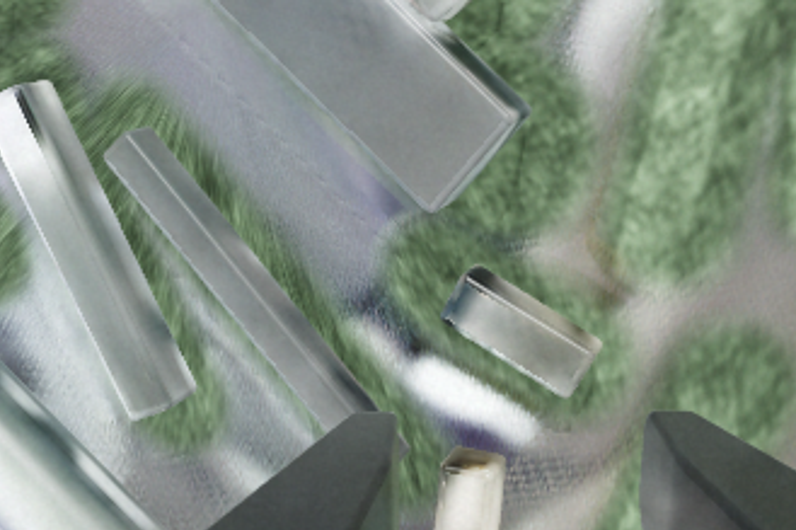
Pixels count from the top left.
Input: Is the TCP nearer the silvery metal bar near <158, 376> or the surface at <453, 296>?
Output: the surface at <453, 296>
Input: Estimate the left/right move needed to align the gripper with the dark grey metal bar near <303, 344>. Roughly is fine. Spell it out.
Output: three centimetres left
Input: What side-to-side motion aligns the claw with the surface at <163, 371>? Roughly is fine. Spell it out.
Output: five centimetres left
